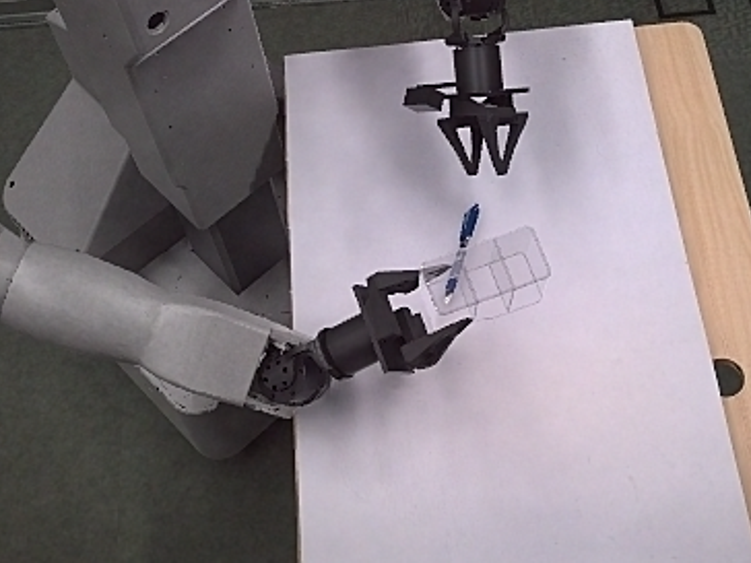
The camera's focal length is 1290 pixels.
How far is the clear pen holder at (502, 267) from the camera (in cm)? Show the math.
Physical size ≈ 14.0 cm
Edges: (423, 303), (546, 259)
Size in the image = √((546 - 423)² + (303 - 259)²) = 131 px
Distance = focal length × physical size / size in the image = 1290 × 14.0 / 131 = 137.9 cm
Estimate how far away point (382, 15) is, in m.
2.709
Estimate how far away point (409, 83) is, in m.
1.784
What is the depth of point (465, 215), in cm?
165.3
